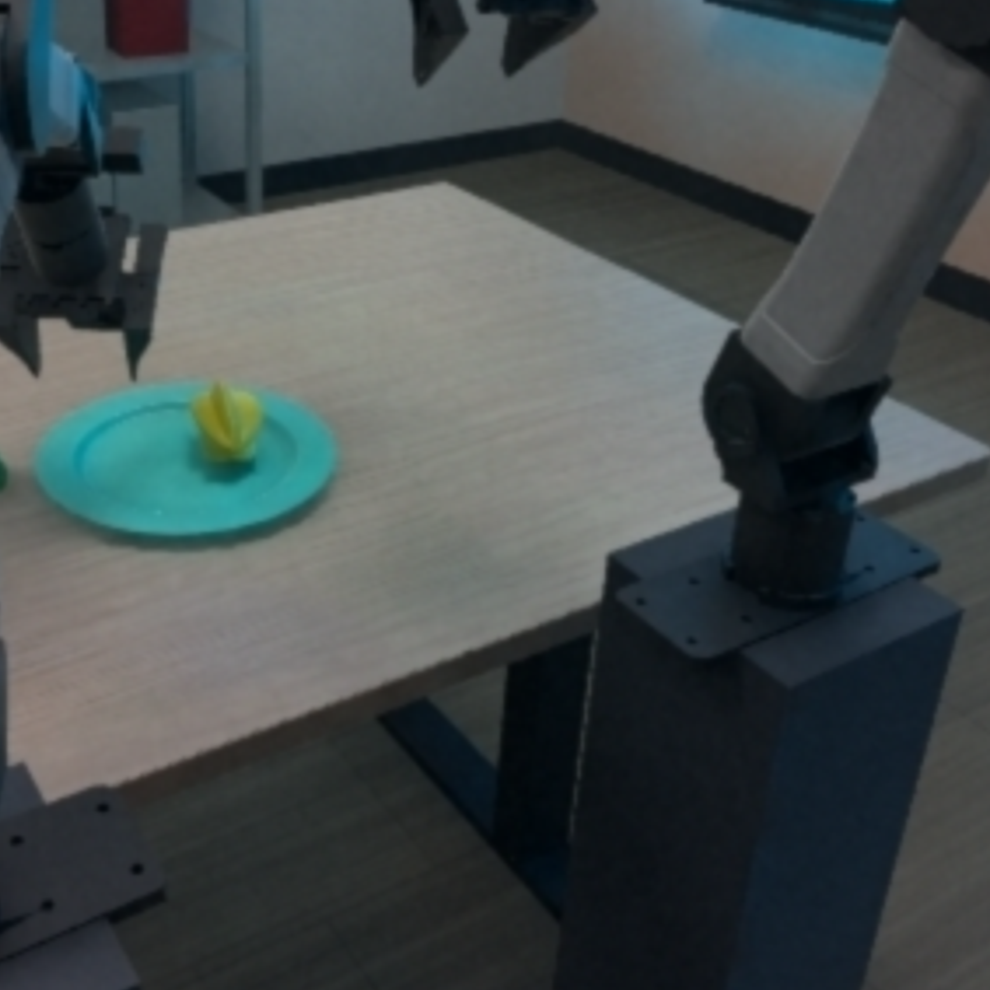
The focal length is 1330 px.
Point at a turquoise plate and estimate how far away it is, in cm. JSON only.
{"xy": [152, 474], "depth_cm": 107.6}
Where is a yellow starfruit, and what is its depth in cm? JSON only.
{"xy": [222, 411], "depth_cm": 107.4}
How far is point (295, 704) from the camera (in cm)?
83.7
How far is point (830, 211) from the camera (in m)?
0.657
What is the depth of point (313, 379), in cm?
125.0
